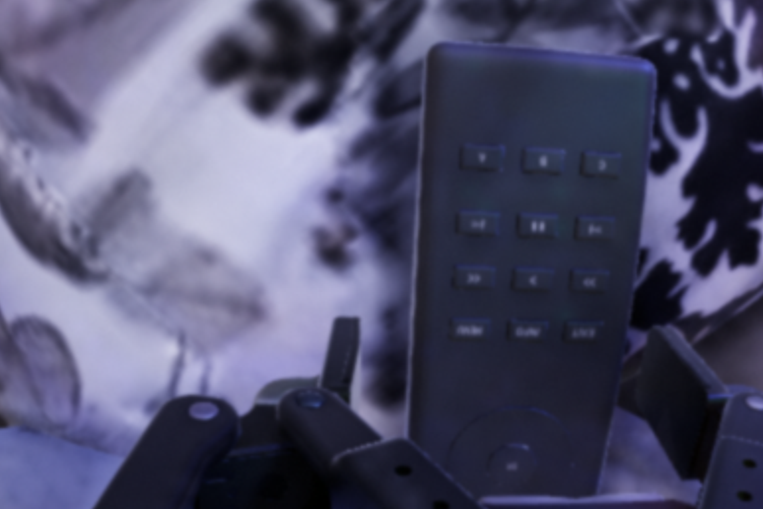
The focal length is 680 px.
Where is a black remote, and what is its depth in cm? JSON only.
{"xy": [541, 302], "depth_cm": 14.7}
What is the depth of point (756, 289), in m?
0.18
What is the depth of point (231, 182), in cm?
15.5
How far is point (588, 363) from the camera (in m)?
0.15
